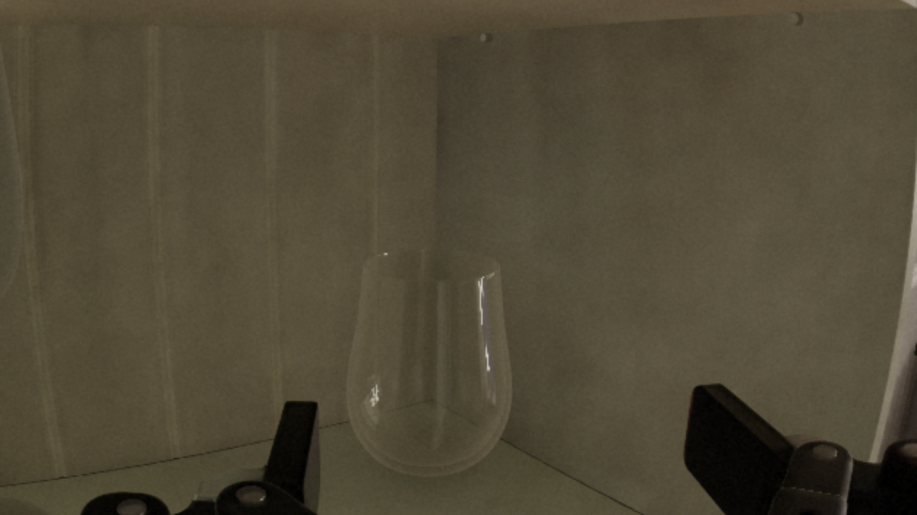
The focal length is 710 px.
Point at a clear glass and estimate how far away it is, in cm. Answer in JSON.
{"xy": [405, 351], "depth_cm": 33.0}
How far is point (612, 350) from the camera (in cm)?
32.2
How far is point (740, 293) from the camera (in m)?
0.262
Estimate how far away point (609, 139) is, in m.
0.321
